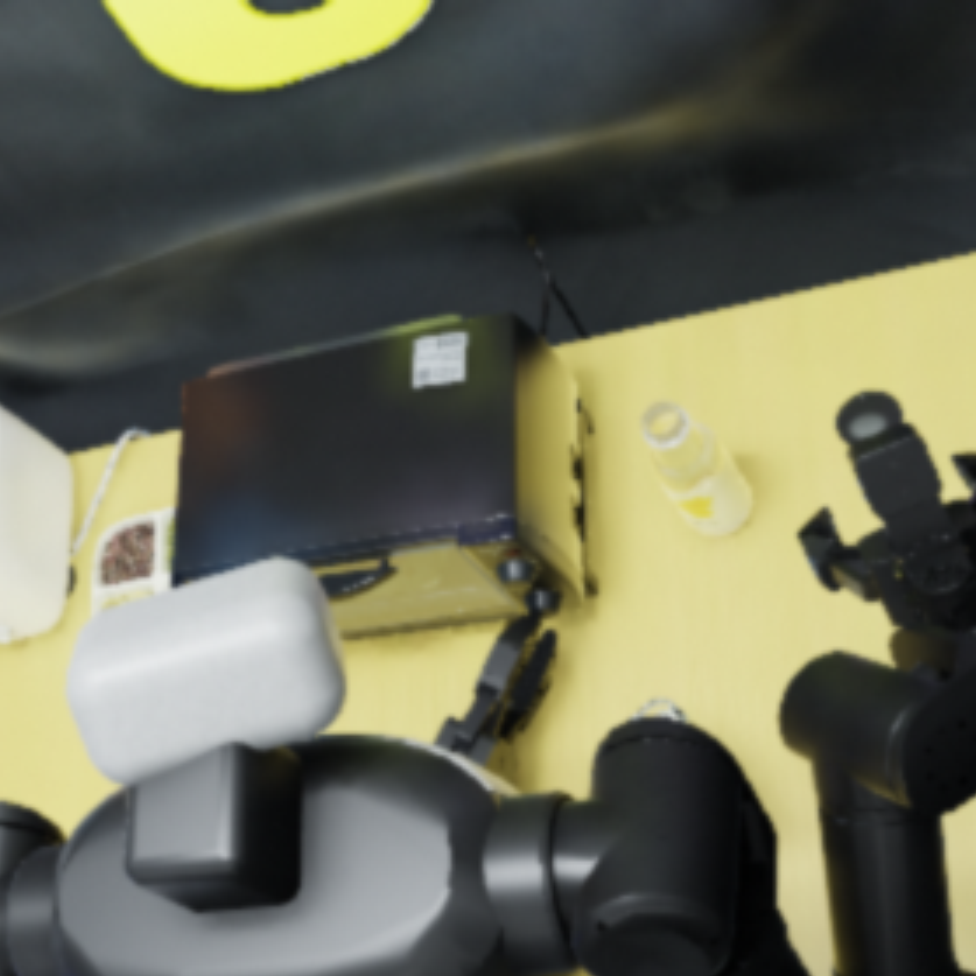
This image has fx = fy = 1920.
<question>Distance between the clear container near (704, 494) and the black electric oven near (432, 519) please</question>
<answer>approx. 0.24 meters</answer>
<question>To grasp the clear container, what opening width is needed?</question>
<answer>approx. 0.06 meters</answer>
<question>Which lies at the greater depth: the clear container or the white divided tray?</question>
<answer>the white divided tray</answer>
